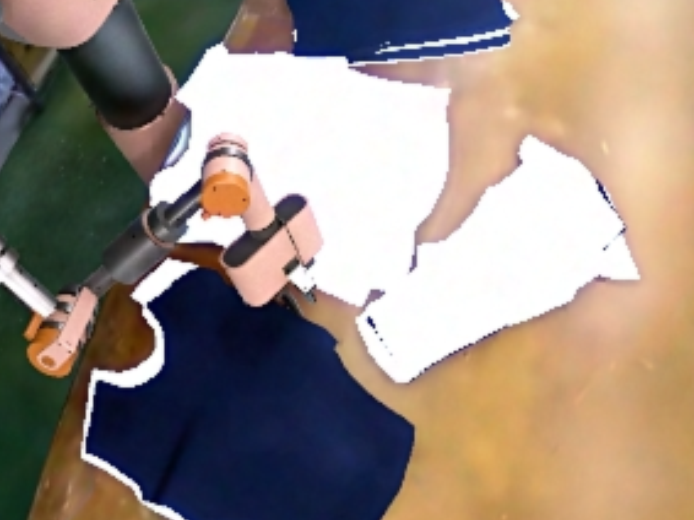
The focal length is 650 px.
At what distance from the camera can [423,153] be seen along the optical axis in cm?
107.2

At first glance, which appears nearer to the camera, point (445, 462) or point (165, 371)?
point (445, 462)

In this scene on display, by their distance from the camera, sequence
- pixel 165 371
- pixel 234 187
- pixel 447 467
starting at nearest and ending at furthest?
pixel 234 187 → pixel 447 467 → pixel 165 371

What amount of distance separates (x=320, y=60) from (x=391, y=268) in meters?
0.424

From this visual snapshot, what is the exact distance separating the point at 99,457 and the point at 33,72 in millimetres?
1694

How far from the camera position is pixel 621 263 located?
0.980 meters

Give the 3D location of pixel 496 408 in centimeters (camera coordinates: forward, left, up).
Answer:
(93.2, -22.0, -22.4)

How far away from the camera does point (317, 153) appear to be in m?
1.085

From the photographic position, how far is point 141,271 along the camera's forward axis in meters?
0.788

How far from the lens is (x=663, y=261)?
0.984 m

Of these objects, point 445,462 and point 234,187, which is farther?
point 445,462

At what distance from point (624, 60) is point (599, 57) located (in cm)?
5.1

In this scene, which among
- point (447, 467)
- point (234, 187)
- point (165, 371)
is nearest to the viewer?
point (234, 187)

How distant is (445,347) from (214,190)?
43.9cm

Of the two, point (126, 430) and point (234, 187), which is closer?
point (234, 187)

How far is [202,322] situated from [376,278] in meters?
0.284

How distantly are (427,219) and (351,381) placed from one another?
289 millimetres

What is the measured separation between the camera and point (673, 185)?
102.8 centimetres

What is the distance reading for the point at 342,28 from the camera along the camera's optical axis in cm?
118.0

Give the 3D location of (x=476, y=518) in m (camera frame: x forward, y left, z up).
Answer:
(0.880, -0.183, -0.380)

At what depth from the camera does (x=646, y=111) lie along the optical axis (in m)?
1.081

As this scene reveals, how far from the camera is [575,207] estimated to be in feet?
3.314

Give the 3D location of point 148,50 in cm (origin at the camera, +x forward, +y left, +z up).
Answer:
(107.5, 36.0, 36.7)
